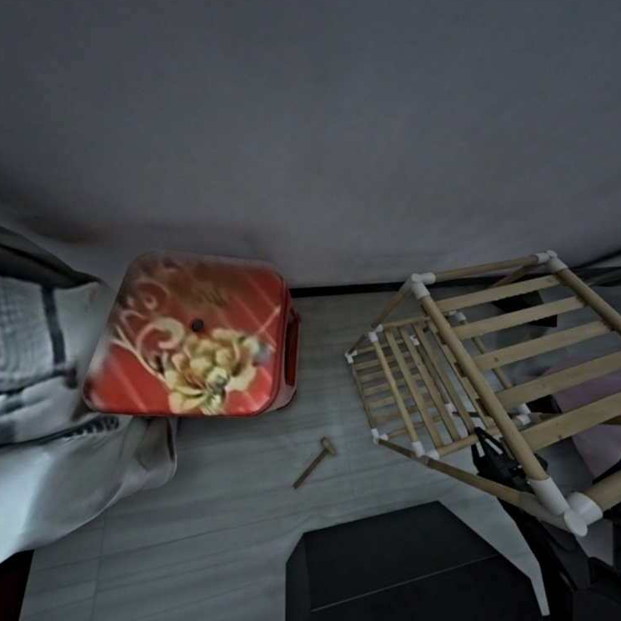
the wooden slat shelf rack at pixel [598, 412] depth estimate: 26.9 cm
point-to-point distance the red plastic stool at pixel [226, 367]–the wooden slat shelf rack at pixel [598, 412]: 56.4 cm
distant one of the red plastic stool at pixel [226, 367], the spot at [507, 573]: the spot at [507, 573]
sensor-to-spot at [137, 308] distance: 34.1 cm
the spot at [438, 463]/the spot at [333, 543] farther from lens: the spot at [333, 543]
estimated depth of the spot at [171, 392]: 30.6 cm
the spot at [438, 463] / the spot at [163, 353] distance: 56.5 cm
